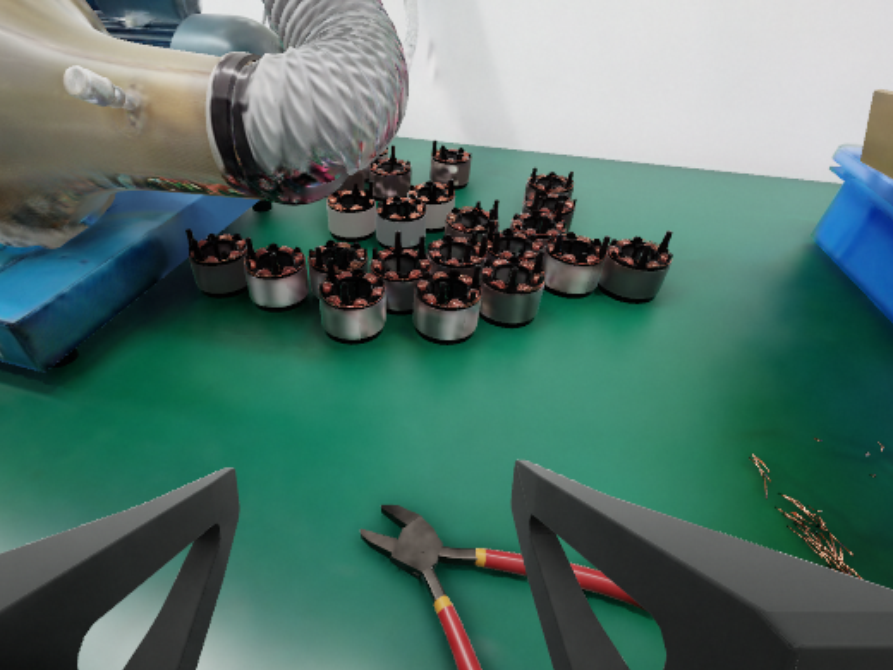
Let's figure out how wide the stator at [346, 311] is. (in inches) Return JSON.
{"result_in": 1.9}

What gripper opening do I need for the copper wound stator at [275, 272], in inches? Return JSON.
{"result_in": 1.9}

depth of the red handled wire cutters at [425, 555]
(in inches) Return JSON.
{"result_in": 8.6}

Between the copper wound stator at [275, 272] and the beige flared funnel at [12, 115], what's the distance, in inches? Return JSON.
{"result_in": 6.8}

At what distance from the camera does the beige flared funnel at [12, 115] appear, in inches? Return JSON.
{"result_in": 10.5}

